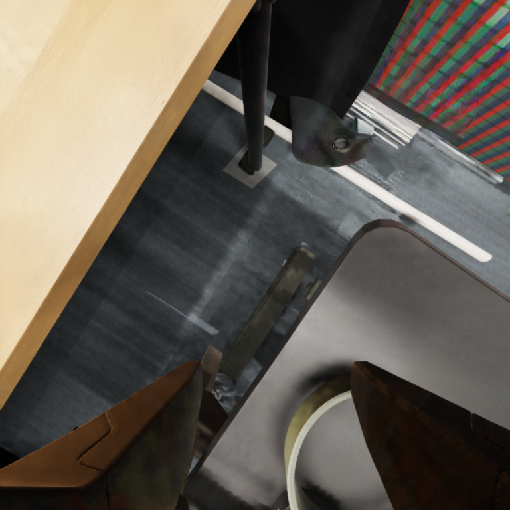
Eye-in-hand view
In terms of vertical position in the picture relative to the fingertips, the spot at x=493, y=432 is further down.
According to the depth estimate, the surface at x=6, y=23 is 17 centimeters from the camera.
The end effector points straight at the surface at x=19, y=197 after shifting 13 centimeters to the left and 5 centimeters up.
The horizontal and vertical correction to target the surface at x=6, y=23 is 13 centimeters to the left and 14 centimeters up.
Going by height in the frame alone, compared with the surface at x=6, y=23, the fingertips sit lower.
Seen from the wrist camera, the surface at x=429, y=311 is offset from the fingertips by 9 centimeters to the right.
